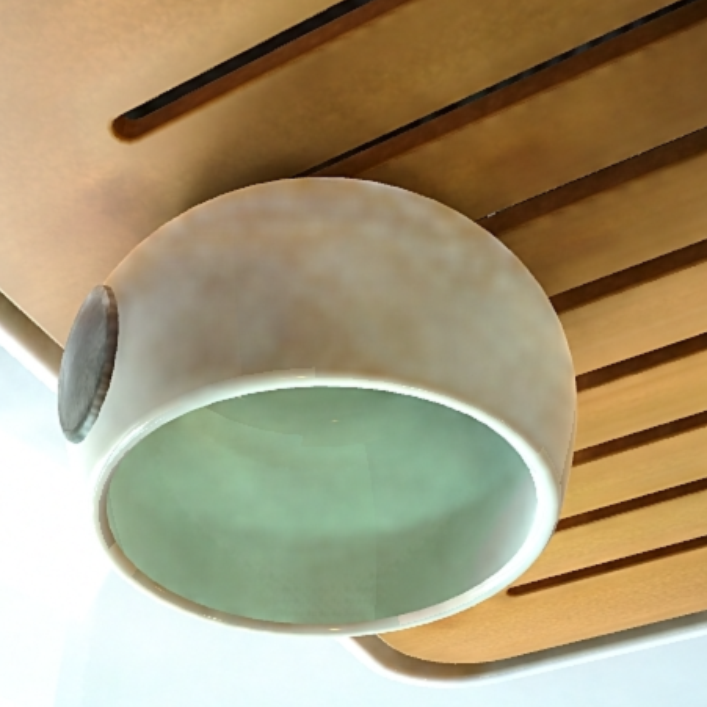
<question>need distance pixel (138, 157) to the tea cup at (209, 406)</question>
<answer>4.3 cm.</answer>
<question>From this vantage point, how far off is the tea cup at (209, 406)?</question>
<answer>16.4 cm.</answer>
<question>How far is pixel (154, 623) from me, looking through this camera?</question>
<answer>27.9 cm.</answer>
